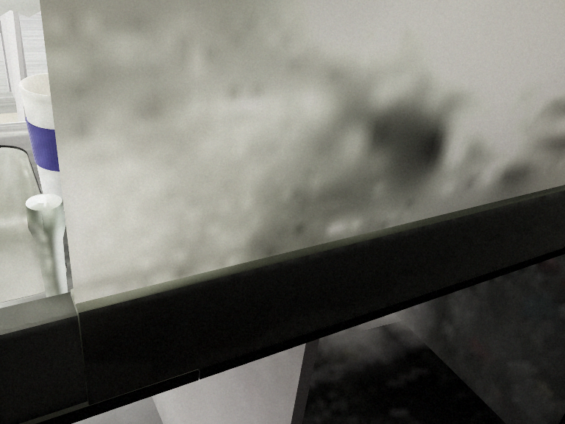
(1) Calculate the distance from the surface at (158, 182) to the surface at (483, 207). Measure in inches. Tell me briefly.
Solution: About 15.5in, straight-line.
(2) Okay, how far behind the surface at (126, 115) does the surface at (254, 128) sit? Measure in inches. Answer in a sentence.
Solution: I'd say 2.2in.
(3) From the camera's point of view, how much farther is the surface at (549, 304) than the surface at (158, 182)? Measure in inches. Tell me briefly.
Solution: Looks like 33.5in.
(4) What is the depth value of the surface at (483, 207)? Measure in inches. Tell me briefly.
Solution: 24.1in, roughly.
(5) How far from the surface at (254, 128) is the surface at (126, 115)? Measure in inches. Tell me briefly.
Solution: About 3.9in apart.
